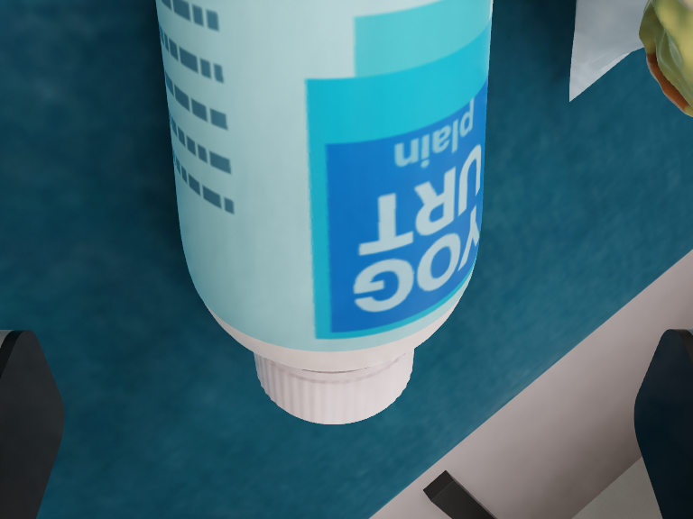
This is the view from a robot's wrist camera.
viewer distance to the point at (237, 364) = 23.1 cm
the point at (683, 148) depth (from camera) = 28.1 cm
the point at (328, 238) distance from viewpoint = 13.5 cm
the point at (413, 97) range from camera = 12.3 cm
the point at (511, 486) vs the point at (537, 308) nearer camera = the point at (537, 308)
